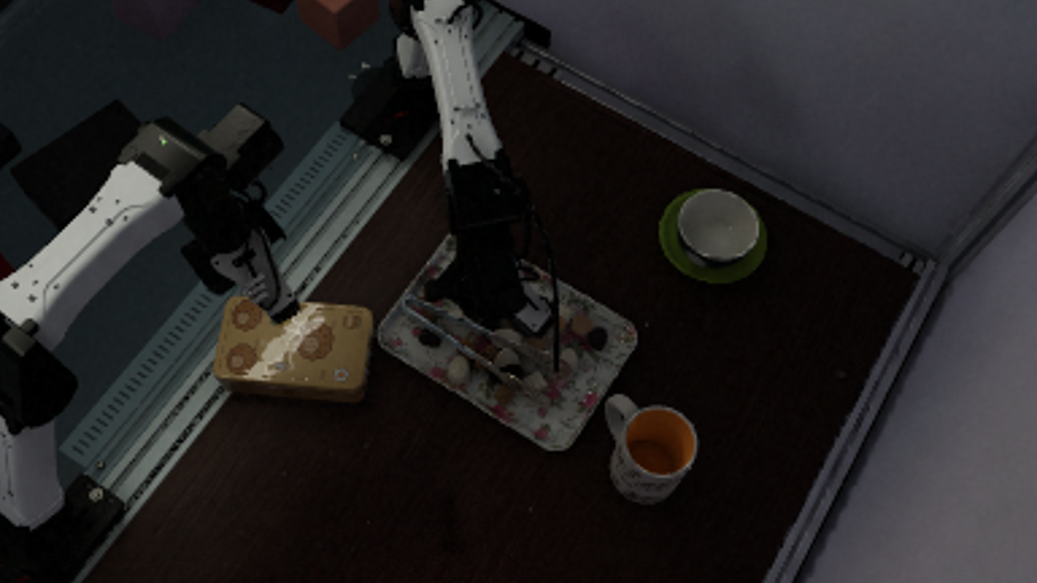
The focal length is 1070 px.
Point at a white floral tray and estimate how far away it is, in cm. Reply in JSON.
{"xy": [398, 327], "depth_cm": 144.6}
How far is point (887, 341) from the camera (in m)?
1.480
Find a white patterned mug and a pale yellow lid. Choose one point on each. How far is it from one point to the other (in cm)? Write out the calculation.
White patterned mug: pixel (654, 438), depth ~ 137.8 cm
Pale yellow lid: pixel (257, 344), depth ~ 137.3 cm
Gap across the image ~ 52.6 cm
Depth gap = 137.8 - 137.3 = 0.5 cm
Total distance = sqrt(gap across the image**2 + depth gap**2) = sqrt(52.6**2 + 0.5**2) = 52.6 cm
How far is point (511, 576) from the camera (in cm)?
131.7
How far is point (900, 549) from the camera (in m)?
1.001
